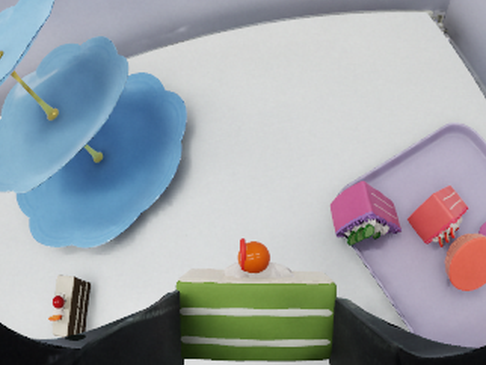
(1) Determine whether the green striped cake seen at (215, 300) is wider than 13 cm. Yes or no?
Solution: No.
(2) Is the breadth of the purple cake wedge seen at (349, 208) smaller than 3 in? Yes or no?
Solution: Yes.
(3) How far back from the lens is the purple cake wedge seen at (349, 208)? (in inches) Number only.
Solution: 11.0
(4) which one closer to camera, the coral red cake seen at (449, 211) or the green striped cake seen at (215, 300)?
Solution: green striped cake
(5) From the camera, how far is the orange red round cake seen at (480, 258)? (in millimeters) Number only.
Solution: 260
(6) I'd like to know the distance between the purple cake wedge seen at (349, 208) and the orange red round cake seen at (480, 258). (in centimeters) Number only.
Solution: 13.6
